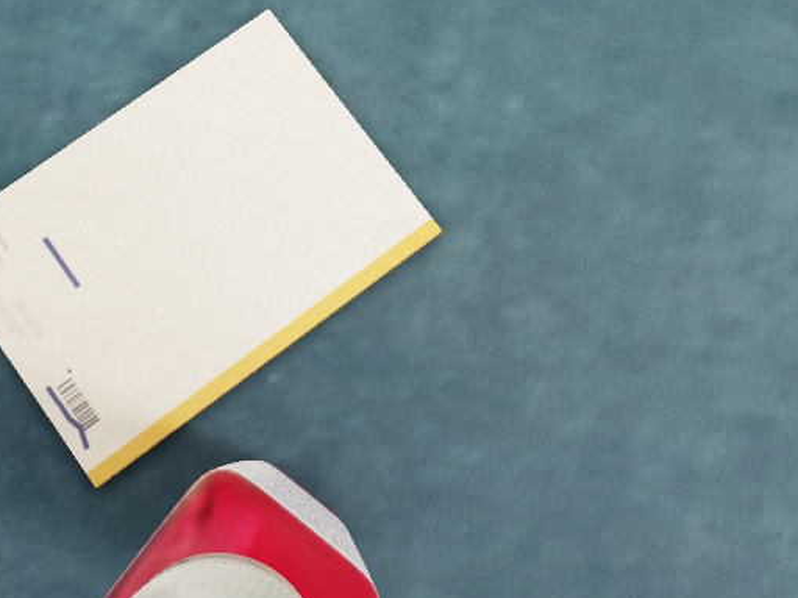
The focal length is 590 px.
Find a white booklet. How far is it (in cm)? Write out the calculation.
Pixel: (275, 199)
Endpoints: (12, 365), (351, 115)
Span in the image = √((351 − 12)² + (365 − 115)²) = 421 px
Physical span ≈ 20.6 cm
Depth = focal length × physical span ÷ span in the image = 590 × 20.6 ÷ 421 = 28.9 cm
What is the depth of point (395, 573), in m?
0.274
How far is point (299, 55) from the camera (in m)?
0.302
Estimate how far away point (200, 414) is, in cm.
28.3
